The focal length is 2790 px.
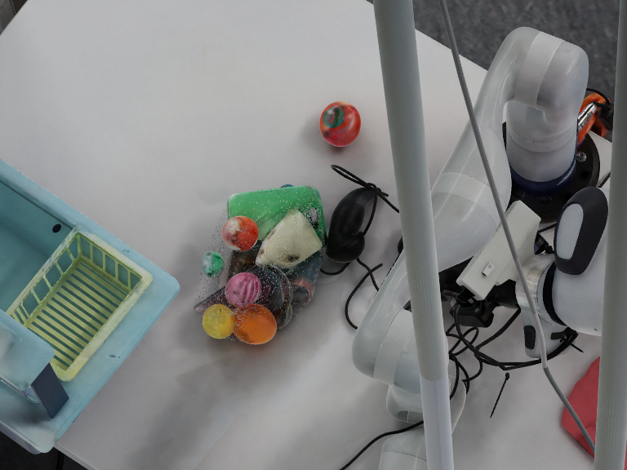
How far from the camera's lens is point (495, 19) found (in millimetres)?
4686

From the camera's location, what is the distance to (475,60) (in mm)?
4660

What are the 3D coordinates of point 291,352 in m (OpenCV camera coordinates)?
(-0.030, 0.157, 3.708)

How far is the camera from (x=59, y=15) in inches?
154.50

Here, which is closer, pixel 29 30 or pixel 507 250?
pixel 507 250

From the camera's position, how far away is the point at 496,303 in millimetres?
3564

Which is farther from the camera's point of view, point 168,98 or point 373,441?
point 168,98

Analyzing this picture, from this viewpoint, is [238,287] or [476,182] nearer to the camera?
[476,182]

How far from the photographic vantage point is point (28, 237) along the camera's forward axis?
3.785 metres

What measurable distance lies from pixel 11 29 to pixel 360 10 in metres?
0.492

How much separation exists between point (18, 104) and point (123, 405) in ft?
1.549

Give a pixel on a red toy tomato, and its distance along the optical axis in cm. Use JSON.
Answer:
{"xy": [344, 120], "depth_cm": 377.8}

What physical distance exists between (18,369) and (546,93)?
73.4cm

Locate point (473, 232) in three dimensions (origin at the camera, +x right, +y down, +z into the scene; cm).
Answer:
(19.3, -0.3, 336.5)

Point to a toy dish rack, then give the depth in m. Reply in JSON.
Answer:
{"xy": [62, 373], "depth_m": 3.607}

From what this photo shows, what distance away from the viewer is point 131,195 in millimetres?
3811

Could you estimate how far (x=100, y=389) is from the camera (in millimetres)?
3709

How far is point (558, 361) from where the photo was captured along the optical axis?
144.67 inches

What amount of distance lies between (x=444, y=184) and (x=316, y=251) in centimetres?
37.3
